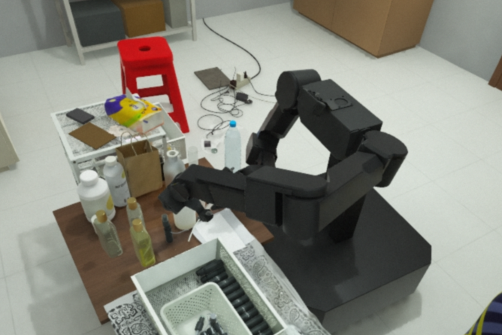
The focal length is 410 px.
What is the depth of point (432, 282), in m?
1.772
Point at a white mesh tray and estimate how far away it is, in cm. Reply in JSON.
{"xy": [146, 281], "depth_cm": 115.1}
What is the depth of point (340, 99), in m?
1.183
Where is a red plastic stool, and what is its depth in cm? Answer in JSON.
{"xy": [149, 59], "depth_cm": 209.4}
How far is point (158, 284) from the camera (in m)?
1.201
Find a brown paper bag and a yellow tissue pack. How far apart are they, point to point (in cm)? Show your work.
Brown paper bag: pixel (149, 172), depth ≈ 143.2 cm
Yellow tissue pack: pixel (136, 120), depth ≈ 143.1 cm
Difference across the image ≈ 18.8 cm
Depth difference = 143.2 - 143.1 = 0.1 cm
Distance = sqrt(difference across the image^2 + depth difference^2) = sqrt(18.8^2 + 0.1^2) = 18.8 cm
